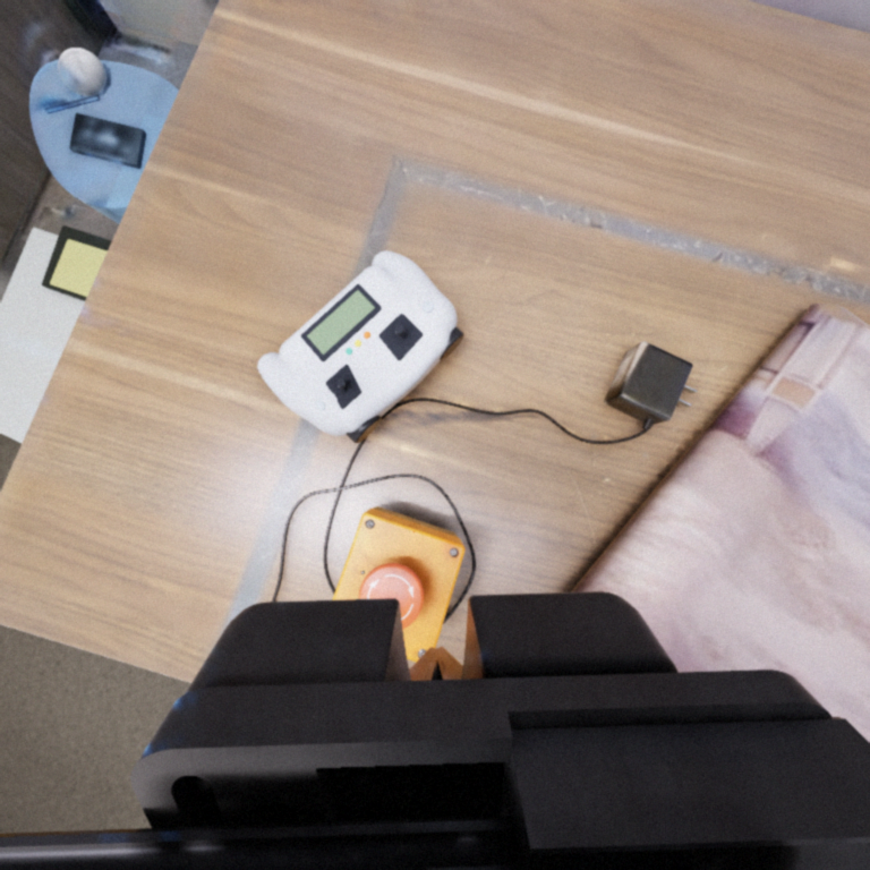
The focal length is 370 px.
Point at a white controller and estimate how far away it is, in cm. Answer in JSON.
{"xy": [356, 377], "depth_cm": 27.3}
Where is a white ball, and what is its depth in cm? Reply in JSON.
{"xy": [80, 73], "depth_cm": 84.2}
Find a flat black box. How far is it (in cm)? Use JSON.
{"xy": [105, 141], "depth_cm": 86.5}
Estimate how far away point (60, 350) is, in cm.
91.4
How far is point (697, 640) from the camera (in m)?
0.262
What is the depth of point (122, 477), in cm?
30.1
